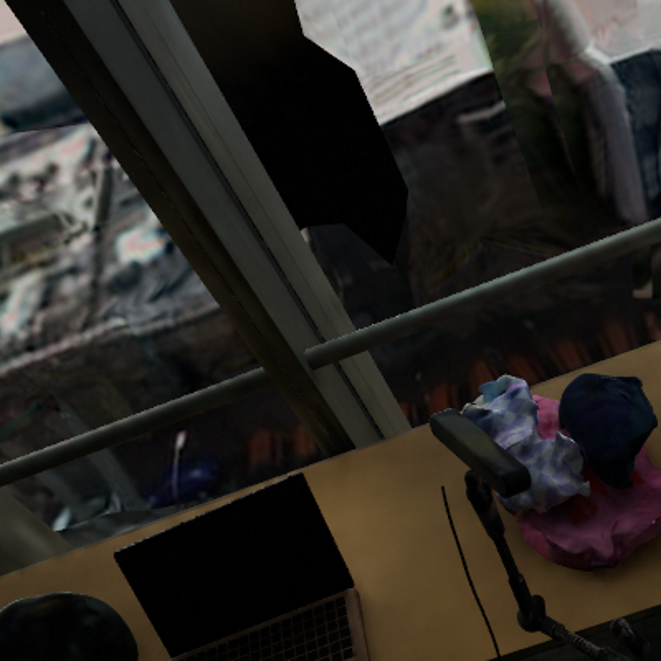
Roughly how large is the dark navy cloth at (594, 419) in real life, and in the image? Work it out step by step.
Physical size ≈ 14.6 cm
Edge pixels: (559, 404), (646, 441)
Size in the image = sqrt((646 - 559)^2 + (441 - 404)^2) = 95 px
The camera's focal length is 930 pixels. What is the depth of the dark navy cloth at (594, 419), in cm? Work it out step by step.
Depth = focal length * physical size / size in the image = 930 * 14.6 / 95 = 142.9 cm
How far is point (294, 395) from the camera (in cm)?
160.0
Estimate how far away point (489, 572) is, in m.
1.417
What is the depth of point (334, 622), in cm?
143.1
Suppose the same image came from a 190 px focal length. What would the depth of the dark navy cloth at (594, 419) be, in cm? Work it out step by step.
Depth = focal length * physical size / size in the image = 190 * 14.6 / 95 = 29.2 cm
